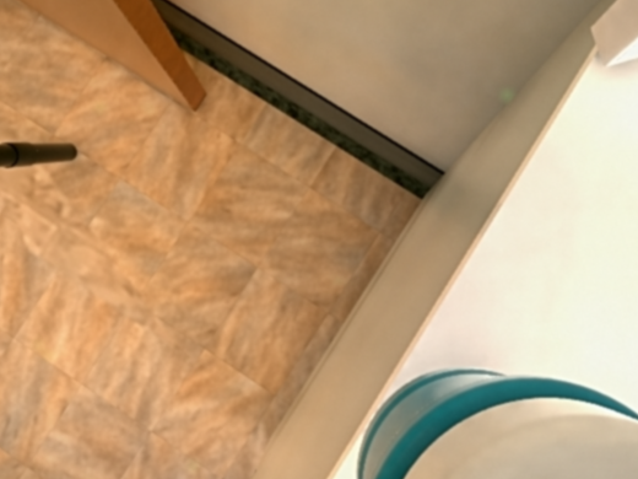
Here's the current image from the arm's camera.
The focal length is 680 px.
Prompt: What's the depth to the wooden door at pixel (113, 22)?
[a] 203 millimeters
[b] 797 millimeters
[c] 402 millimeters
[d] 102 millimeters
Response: [b] 797 millimeters

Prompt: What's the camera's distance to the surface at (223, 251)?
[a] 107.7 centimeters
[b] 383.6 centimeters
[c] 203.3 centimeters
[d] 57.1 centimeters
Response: [a] 107.7 centimeters

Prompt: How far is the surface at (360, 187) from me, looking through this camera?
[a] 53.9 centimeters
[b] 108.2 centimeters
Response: [b] 108.2 centimeters

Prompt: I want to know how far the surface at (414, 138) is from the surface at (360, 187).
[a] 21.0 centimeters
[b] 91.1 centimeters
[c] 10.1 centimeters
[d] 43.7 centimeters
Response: [a] 21.0 centimeters

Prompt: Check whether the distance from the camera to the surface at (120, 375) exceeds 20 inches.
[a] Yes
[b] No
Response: [a] Yes

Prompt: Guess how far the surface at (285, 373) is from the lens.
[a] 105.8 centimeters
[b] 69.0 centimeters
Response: [a] 105.8 centimeters

